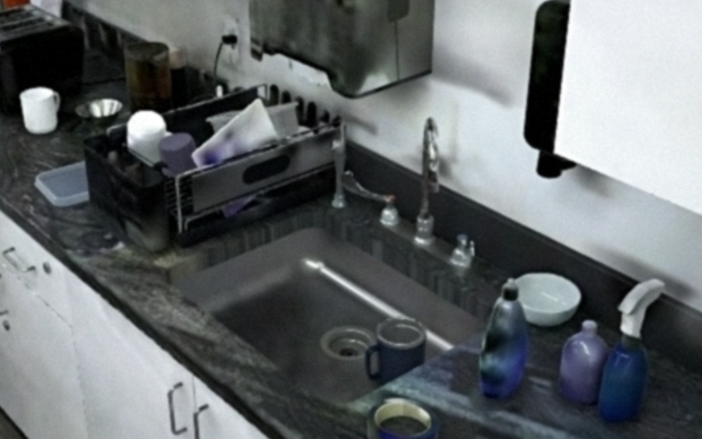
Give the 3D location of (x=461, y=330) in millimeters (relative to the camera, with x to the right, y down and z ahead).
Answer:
(205, 206, 1969)

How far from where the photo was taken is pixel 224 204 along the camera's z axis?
2061 mm

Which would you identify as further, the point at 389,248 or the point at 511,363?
the point at 389,248

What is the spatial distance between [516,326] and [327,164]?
2.388ft

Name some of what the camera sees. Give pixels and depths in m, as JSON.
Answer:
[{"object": "base cabinet door", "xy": [42, 386], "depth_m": 2.464}, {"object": "cutlery caddy", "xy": [125, 195], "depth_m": 2.021}, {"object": "black dish rack", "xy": [293, 174], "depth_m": 2.157}, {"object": "blue dish soap bottle", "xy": [501, 353], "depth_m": 1.606}]

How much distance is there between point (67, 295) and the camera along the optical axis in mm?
2135

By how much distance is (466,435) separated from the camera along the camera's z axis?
1589 millimetres

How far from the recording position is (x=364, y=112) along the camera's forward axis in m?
2.19

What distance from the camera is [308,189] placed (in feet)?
7.18

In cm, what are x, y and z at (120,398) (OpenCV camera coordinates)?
(-46.2, 35.9, 209.4)

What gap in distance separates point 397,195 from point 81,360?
29.49 inches

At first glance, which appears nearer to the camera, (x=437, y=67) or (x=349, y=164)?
(x=437, y=67)

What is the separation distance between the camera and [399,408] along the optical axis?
1618mm

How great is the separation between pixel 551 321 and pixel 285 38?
2.321 ft

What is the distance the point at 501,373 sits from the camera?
1623 mm

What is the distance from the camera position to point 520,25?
1797 mm

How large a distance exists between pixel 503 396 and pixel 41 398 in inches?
51.31

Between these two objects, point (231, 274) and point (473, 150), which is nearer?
point (473, 150)
